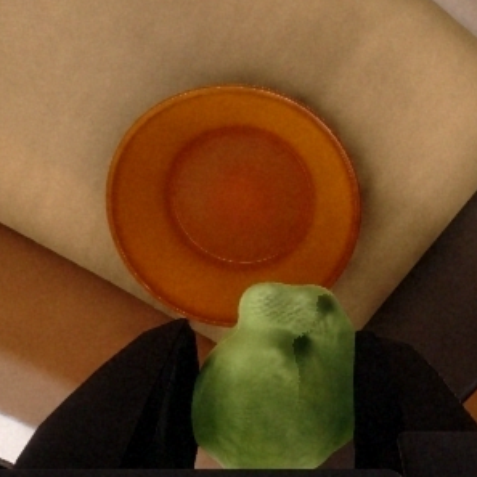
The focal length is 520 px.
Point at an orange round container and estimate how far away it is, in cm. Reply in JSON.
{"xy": [211, 222], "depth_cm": 18.9}
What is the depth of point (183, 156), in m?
0.18
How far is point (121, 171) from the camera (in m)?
0.16
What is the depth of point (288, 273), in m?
0.19
